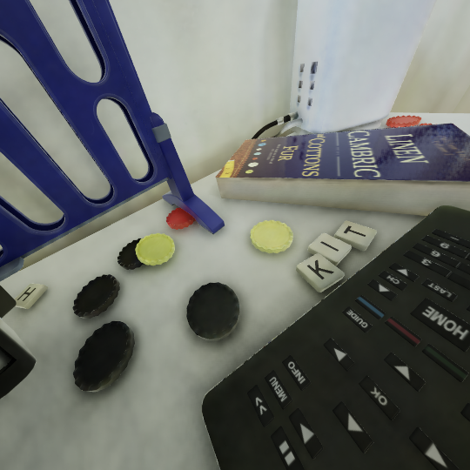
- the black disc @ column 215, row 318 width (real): 1.3 inches
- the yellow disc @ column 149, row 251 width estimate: 1.3 inches
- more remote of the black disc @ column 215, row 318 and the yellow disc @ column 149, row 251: The yellow disc
